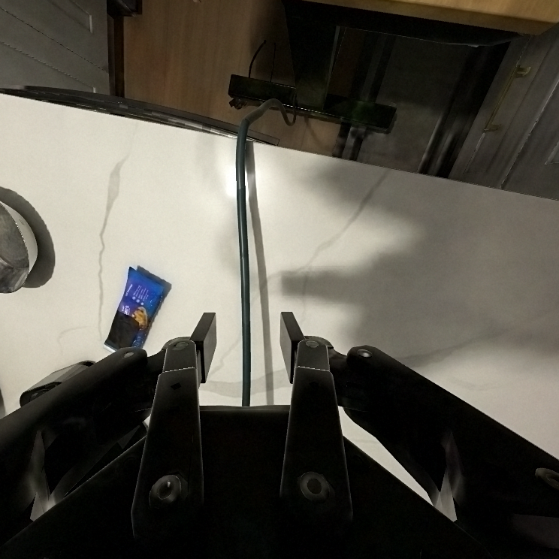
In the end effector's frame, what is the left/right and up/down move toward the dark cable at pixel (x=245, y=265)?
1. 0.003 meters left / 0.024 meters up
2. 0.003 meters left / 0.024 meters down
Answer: 1
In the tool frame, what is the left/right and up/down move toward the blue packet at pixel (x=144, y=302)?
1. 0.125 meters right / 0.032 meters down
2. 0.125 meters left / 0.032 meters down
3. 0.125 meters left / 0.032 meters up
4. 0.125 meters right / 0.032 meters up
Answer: 2
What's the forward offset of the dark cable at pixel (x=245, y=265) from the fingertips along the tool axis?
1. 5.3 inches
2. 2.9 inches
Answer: 2
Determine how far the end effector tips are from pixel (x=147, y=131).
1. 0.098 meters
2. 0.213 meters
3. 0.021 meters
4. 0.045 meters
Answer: 2
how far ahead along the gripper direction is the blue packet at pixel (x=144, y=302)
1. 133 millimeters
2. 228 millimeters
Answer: 1
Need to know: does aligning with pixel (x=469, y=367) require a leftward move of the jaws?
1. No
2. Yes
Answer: 1
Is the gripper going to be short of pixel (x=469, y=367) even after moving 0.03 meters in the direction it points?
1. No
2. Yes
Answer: 2
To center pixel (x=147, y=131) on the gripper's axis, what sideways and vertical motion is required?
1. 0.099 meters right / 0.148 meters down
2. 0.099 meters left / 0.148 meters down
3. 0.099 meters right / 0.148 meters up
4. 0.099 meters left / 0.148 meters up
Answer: 4
